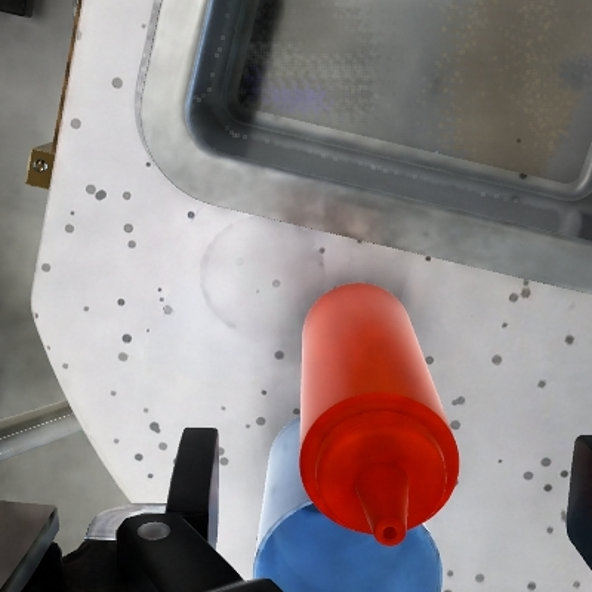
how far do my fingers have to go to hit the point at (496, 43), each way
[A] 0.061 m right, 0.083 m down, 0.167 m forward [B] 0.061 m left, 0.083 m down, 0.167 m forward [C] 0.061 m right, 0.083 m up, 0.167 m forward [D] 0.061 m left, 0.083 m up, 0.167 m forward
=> [C] 0.061 m right, 0.083 m up, 0.167 m forward
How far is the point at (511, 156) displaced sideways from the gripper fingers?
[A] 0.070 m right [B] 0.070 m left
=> [A] 0.070 m right
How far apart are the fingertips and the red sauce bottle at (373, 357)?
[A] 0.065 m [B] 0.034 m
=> [B] 0.034 m
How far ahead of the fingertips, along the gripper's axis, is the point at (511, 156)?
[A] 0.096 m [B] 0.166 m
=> [B] 0.166 m
